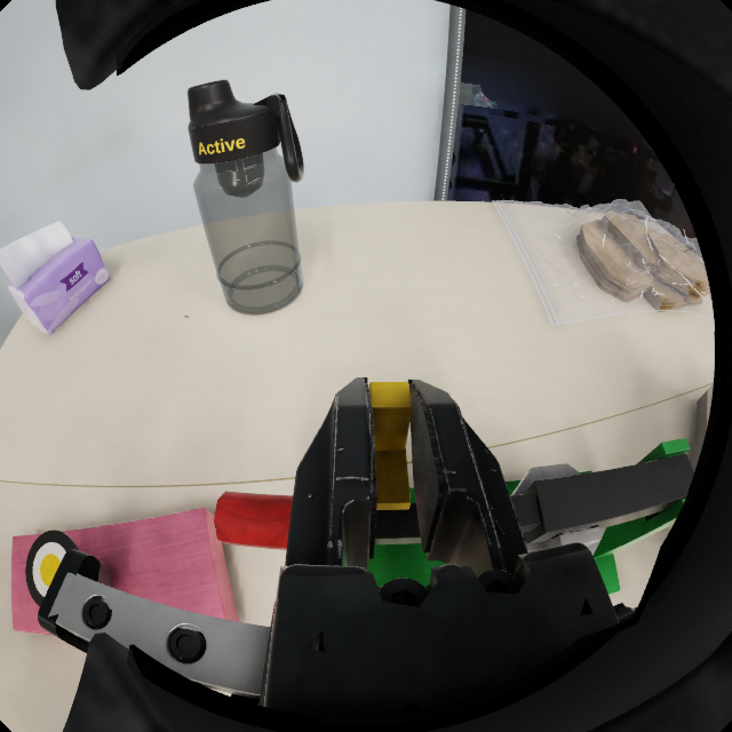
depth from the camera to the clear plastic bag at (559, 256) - 36 cm.
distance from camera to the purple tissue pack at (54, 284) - 28 cm.
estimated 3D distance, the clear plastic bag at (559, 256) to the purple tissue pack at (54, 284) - 60 cm.
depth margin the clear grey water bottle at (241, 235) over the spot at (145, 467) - 4 cm.
